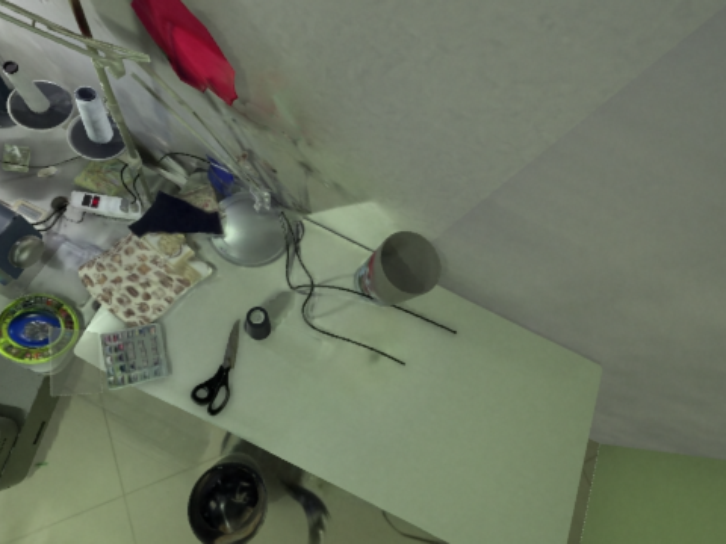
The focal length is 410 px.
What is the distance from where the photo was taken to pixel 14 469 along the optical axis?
115.6cm

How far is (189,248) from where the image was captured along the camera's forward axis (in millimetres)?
888

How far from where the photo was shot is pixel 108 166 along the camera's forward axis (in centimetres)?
94.4

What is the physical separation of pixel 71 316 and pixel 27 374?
0.592m

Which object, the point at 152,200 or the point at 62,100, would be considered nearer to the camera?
the point at 62,100

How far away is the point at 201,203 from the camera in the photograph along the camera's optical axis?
0.926 meters

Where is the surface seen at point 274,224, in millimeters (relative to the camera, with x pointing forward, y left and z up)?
(980, 226, 117)

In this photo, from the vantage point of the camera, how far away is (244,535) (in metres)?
1.217

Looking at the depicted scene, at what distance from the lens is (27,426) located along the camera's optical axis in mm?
1173

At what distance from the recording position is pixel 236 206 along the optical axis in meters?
0.959

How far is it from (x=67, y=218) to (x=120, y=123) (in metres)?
0.358

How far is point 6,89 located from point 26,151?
0.149 m

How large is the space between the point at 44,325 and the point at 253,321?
1.556 feet

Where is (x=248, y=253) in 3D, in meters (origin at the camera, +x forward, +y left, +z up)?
(0.944, 0.280, 0.045)

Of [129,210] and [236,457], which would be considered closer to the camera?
[129,210]

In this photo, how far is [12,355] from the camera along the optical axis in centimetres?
77.7

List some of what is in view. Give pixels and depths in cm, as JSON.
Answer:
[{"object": "black waste bin", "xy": [241, 490], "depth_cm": 126.4}, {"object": "neon green bobbin ring", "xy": [29, 357], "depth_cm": 78.4}, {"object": "grey cylindrical container", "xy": [409, 256], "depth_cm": 99.9}, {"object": "cream teapot print fabric", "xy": [118, 281], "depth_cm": 83.5}, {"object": "silver desk lamp", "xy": [247, 244], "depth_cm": 94.1}]
